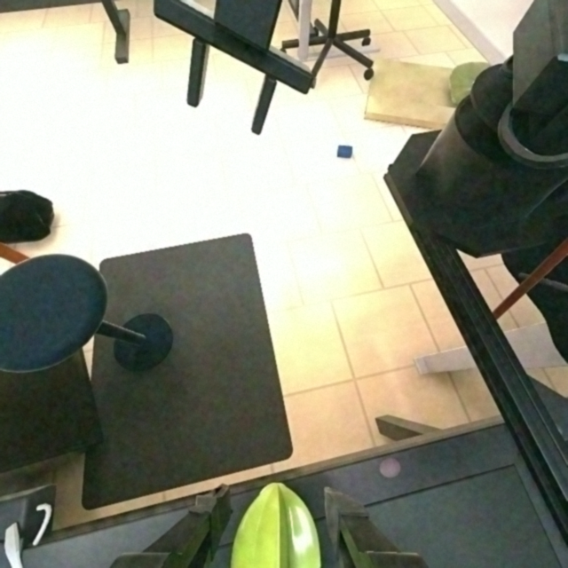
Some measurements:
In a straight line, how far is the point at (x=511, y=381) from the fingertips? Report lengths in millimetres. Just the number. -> 183
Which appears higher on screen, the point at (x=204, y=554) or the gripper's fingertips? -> the gripper's fingertips
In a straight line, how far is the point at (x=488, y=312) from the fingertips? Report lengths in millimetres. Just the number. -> 207
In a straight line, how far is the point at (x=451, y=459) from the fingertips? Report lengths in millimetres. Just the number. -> 130
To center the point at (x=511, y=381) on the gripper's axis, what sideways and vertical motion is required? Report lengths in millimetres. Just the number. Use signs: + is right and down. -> 172, -59
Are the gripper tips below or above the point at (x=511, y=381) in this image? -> below
